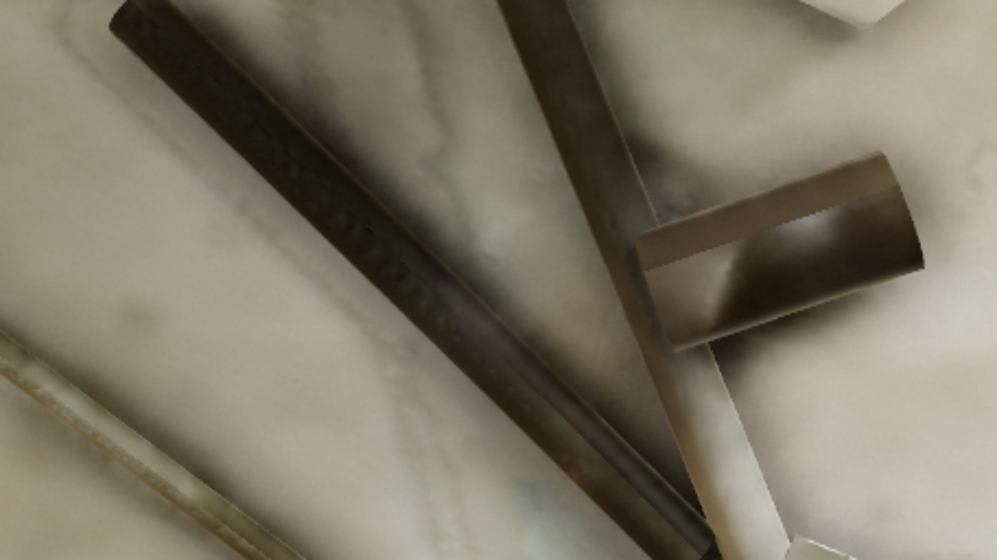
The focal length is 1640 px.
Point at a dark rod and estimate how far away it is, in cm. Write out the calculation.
Position in the image: (357, 211)
Opposite edges: (126, 1), (699, 559)
Apparent size = √((699 − 126)² + (559 − 1)²) = 800 px
Actual size ≈ 7.7 cm
Depth = focal length × actual size / apparent size = 1640 × 7.7 / 800 = 15.8 cm
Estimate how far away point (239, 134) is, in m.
0.158
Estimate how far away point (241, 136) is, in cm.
15.8
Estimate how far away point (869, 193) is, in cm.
14.8
